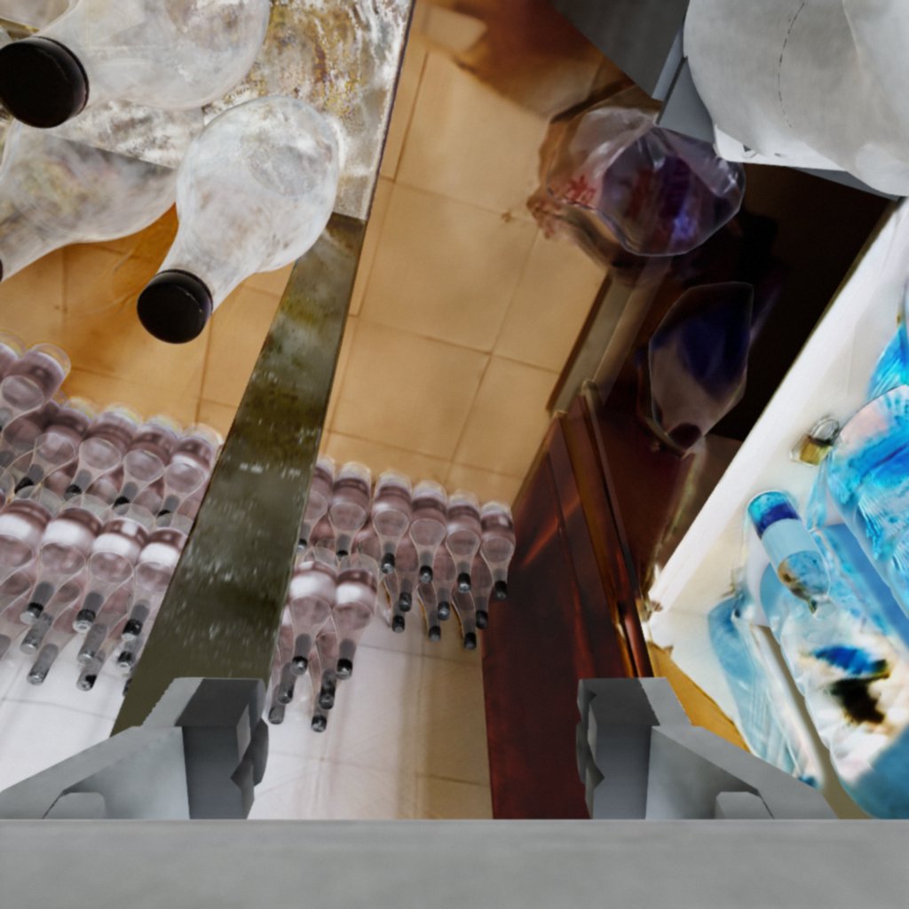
Wrist camera up/down from the tool axis toward the bottle at x=283, y=160 = up
Wrist camera up/down from the tool axis toward pixel x=846, y=129 = up
Wrist camera up/down from the tool axis toward pixel x=182, y=342 = up
